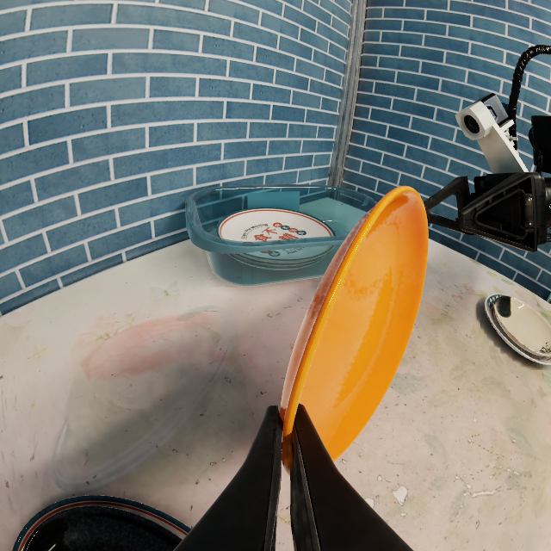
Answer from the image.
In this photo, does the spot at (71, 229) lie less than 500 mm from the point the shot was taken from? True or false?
True

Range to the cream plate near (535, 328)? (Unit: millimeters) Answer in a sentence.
From the lens, the cream plate near (535, 328) is about 339 mm away.

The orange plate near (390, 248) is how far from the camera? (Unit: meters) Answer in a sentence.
The range from the camera to the orange plate near (390, 248) is 0.144 m.

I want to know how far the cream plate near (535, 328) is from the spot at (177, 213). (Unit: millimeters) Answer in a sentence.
The direct distance between the cream plate near (535, 328) and the spot at (177, 213) works out to 695 mm.

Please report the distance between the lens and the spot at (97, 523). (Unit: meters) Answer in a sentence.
The spot at (97, 523) has a depth from the camera of 0.110 m.

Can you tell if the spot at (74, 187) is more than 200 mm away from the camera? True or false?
True

